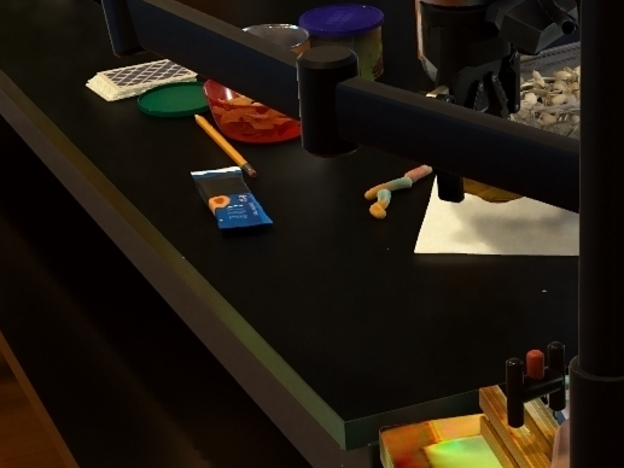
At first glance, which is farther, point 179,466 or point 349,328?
point 179,466

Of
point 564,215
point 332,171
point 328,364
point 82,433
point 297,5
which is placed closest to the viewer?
point 328,364

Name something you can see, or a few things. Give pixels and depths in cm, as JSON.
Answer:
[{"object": "green round lid", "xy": [191, 97], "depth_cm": 243.0}, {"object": "snack bar", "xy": [228, 182], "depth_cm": 217.7}]

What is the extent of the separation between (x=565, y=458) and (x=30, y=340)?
1330mm

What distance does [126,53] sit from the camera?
1.476m

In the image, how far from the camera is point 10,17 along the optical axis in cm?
272.4

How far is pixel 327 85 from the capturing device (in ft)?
4.245

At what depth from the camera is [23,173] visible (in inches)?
120.60

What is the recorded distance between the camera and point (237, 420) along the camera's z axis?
2400 mm

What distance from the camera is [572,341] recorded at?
1867mm

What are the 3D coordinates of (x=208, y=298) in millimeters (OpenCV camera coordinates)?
(-88, 55, 2020)

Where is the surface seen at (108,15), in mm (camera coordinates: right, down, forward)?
(-127, -136, 1478)

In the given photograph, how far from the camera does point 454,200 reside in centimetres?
203.0

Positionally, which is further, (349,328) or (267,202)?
(267,202)

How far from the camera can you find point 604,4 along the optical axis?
112.5 cm

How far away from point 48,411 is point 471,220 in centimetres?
57.1

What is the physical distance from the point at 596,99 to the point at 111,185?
44.68 inches

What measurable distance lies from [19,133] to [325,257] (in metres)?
0.728
